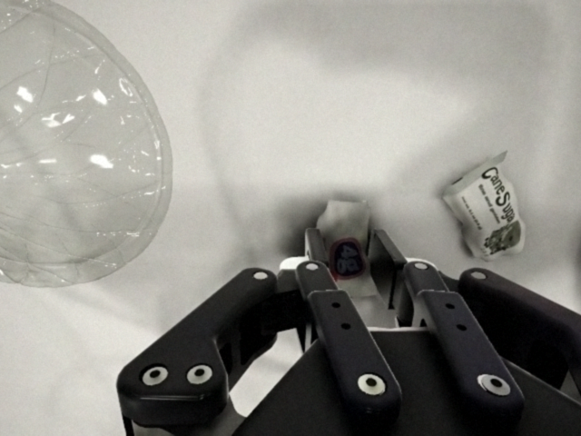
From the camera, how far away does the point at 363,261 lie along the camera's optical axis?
164 mm

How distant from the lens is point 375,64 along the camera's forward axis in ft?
0.472

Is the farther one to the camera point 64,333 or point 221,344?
point 64,333

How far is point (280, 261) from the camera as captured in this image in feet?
0.579

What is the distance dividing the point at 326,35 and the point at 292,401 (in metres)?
0.132

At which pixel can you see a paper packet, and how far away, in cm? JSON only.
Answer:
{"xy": [495, 193], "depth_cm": 15.7}

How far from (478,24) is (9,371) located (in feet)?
0.956

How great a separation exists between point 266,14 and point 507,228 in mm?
145

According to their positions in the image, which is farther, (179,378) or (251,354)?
(251,354)

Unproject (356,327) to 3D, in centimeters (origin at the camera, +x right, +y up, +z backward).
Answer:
(1.7, -2.7, -8.6)

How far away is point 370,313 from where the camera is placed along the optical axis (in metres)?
0.190

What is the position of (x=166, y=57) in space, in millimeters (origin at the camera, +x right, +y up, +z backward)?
(-50, 65, -141)

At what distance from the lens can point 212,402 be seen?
0.074 metres

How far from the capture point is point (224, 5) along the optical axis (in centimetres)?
13.5

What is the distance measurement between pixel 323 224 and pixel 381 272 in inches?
1.34

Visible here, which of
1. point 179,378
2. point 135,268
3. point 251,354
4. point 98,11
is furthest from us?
point 135,268

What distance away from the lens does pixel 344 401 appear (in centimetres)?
6.9

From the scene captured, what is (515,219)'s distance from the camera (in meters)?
0.163
